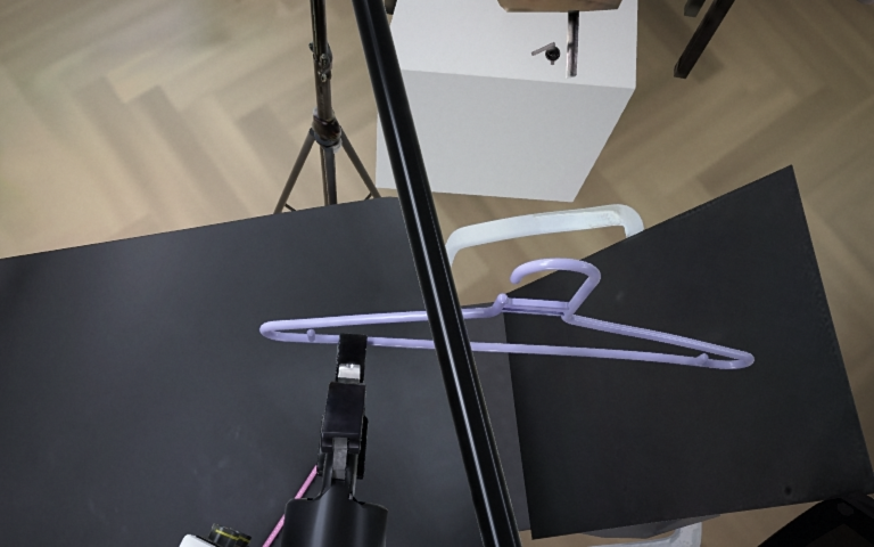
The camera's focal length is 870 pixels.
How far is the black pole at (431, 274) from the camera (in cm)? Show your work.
Physical size: about 2.2 cm
Opposite edges: (417, 278), (451, 269)
Size in pixels = sqrt((451 - 417)^2 + (278 - 269)^2) = 35 px
Depth = focal length * physical size / size in pixels = 870 * 2.2 / 35 = 54.7 cm
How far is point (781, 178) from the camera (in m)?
1.217
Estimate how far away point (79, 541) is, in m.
1.181
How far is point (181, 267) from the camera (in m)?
1.324
